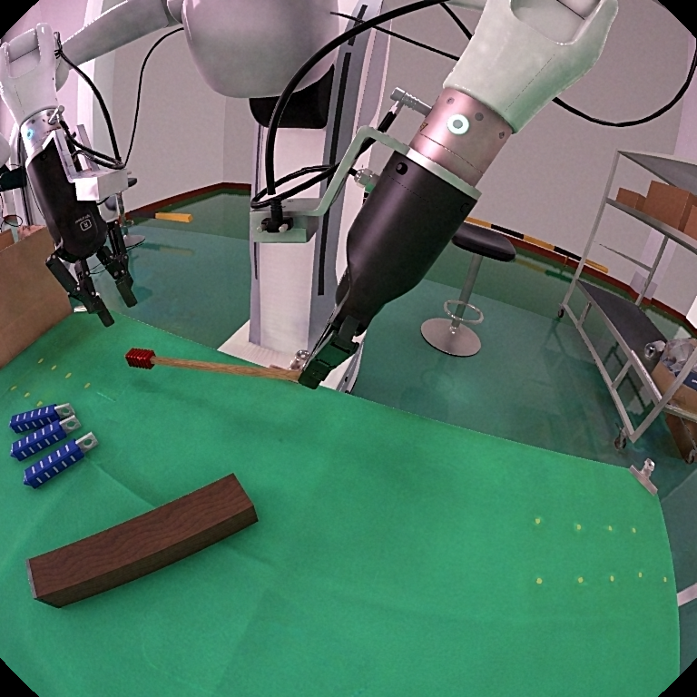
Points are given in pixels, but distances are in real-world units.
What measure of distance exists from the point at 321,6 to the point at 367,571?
2.578ft

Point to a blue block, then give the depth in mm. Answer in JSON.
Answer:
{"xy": [76, 450], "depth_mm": 281}

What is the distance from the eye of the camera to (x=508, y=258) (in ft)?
4.44

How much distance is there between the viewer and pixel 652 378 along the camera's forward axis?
1.13 meters

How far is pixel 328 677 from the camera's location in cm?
17.1

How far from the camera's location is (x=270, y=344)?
1.06 meters

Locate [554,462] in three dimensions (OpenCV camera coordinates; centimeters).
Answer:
(30.1, 16.7, 38.4)

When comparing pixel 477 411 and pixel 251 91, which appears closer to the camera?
pixel 251 91

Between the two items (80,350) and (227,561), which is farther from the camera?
(80,350)

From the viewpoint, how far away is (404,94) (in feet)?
0.55

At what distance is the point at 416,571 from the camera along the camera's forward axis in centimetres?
26.4

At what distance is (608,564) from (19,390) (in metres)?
0.92

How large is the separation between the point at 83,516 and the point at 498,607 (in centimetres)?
45.8

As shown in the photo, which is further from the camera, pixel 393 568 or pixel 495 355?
pixel 495 355

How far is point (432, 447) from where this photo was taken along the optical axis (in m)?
0.40

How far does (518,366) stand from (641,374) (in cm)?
75.0

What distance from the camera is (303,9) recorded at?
0.986ft

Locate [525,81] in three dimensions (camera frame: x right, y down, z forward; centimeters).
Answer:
(10.6, -16.0, 12.4)
